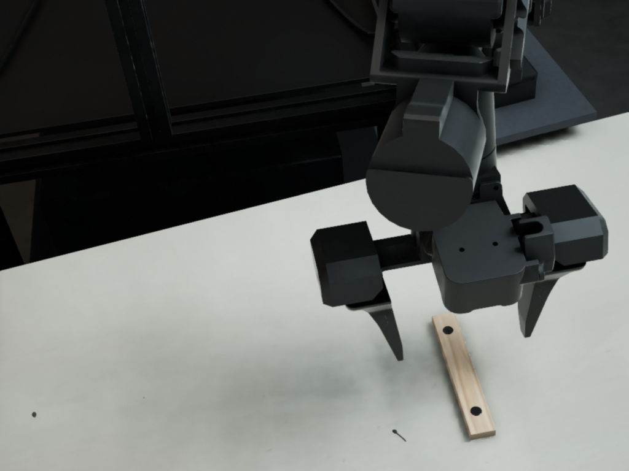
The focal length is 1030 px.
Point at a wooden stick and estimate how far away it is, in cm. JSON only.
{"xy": [447, 339], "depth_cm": 75.8}
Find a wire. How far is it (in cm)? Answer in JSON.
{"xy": [4, 62], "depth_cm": 110.5}
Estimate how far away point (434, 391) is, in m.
0.734
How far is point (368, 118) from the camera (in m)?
1.036
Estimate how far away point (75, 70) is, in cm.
109.3
